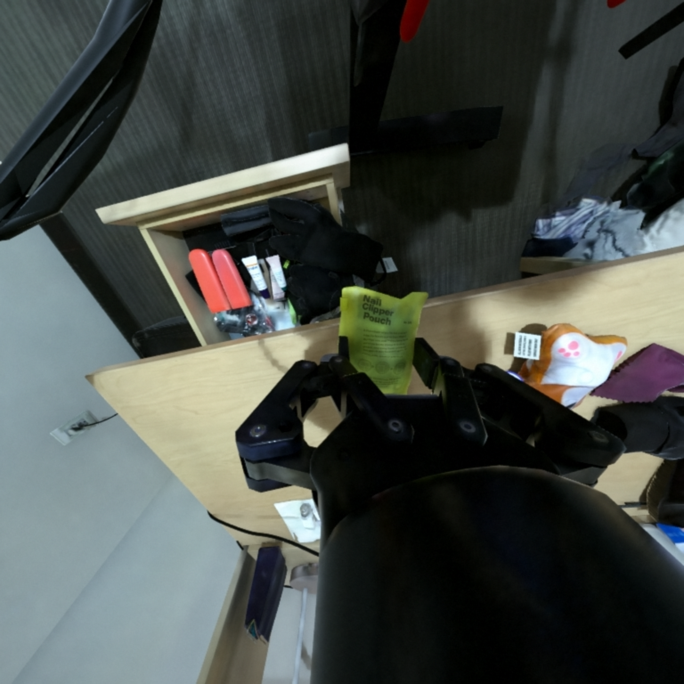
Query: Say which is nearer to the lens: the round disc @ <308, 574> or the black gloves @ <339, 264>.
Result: the black gloves
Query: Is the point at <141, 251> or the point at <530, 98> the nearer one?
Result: the point at <530, 98>
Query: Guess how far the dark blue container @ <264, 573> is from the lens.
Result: approx. 475 mm
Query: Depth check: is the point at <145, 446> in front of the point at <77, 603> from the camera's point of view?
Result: no
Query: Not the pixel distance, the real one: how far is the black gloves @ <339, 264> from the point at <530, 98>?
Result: approx. 1036 mm
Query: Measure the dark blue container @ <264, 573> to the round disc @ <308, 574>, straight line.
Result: approx. 126 mm
